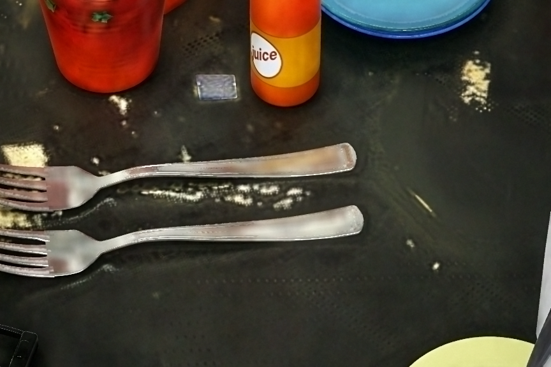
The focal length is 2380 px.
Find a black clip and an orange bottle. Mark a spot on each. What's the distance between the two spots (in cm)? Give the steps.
Black clip: at (27, 351), depth ≈ 102.8 cm
Orange bottle: at (296, 64), depth ≈ 109.6 cm
Difference in the image plane ≈ 17.4 cm
Depth difference = 109.6 - 102.8 = 6.8 cm
Total distance = √(difference in the image plane² + depth difference²) = √(17.4² + 6.8²) = 18.7 cm
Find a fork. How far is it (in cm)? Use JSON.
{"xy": [83, 251], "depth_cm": 106.9}
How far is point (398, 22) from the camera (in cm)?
114.1
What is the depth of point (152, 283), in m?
1.06
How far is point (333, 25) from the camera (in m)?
1.15
